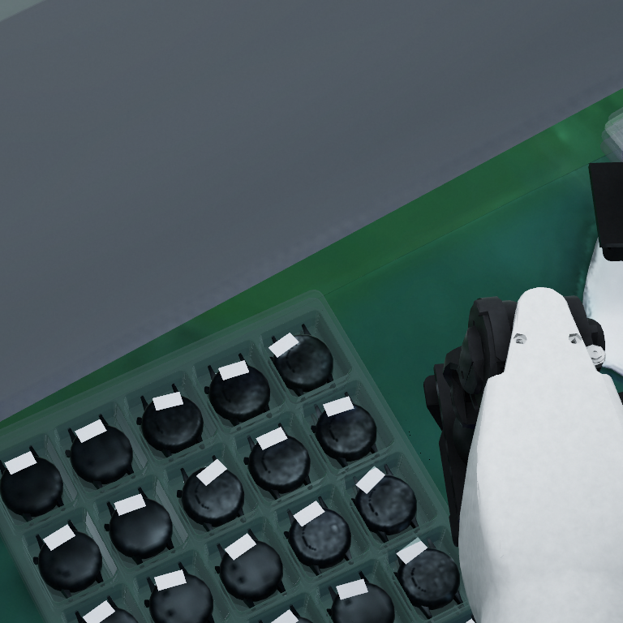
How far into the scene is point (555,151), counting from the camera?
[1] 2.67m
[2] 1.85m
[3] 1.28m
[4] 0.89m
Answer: 2
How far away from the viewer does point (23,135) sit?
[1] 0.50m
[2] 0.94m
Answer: 2
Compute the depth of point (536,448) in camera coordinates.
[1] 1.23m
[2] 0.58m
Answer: 1
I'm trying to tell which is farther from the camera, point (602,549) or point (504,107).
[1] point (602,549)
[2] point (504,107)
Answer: 1
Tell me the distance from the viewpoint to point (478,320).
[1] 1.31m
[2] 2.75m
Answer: 1
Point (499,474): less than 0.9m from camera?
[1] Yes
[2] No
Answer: 2
